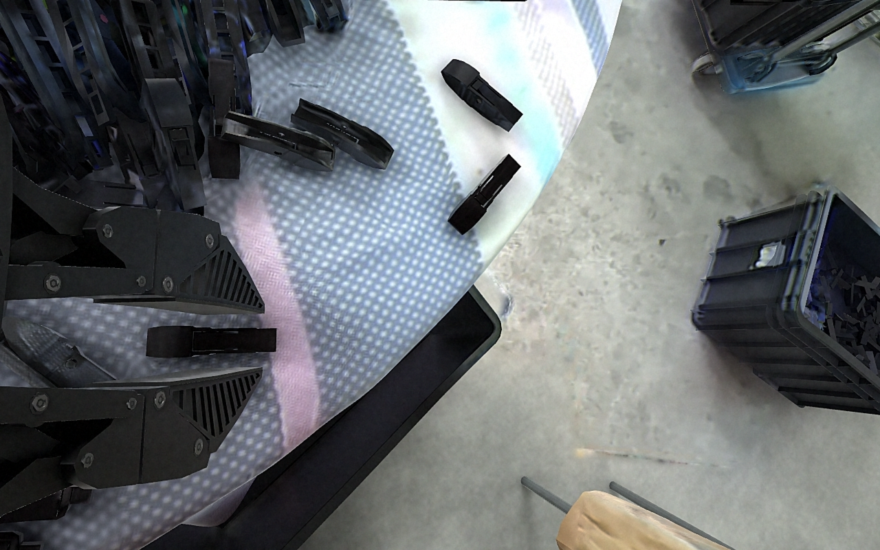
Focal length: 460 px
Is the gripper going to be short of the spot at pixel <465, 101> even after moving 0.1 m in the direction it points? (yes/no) No
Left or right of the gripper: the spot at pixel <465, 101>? Right
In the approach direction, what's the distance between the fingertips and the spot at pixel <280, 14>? Approximately 2 cm
